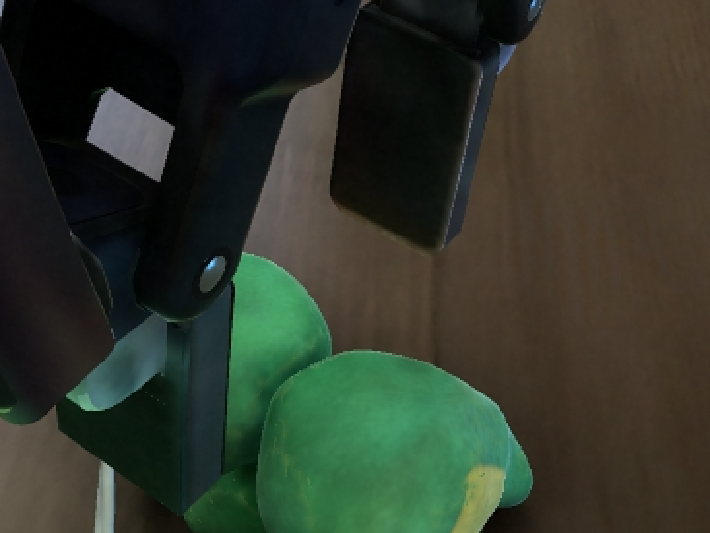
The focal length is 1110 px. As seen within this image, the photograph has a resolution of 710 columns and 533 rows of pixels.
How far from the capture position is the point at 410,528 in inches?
6.09

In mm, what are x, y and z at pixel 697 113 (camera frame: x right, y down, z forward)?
(88, -40, 284)

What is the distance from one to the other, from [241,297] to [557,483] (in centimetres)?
6.6

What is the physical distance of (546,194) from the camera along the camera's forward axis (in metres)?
0.25

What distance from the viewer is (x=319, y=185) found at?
24.7 cm

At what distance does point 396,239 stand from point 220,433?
0.06 metres

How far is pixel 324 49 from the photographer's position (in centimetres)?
9.5

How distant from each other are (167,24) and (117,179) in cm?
1.8

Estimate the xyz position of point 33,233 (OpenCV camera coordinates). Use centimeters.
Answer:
(-2.3, -0.2, 7.9)

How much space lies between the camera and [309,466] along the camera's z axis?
6.18 inches

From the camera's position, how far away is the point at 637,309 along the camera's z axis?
0.23m

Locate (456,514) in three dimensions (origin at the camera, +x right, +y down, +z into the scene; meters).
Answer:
(0.014, 0.035, 0.158)

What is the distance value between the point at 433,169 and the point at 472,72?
0.02 m

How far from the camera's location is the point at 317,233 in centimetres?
23.5

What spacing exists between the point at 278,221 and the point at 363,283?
25 mm

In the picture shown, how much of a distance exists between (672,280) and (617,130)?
5.3 cm

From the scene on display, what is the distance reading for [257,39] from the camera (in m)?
0.09

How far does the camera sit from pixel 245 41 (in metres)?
0.09
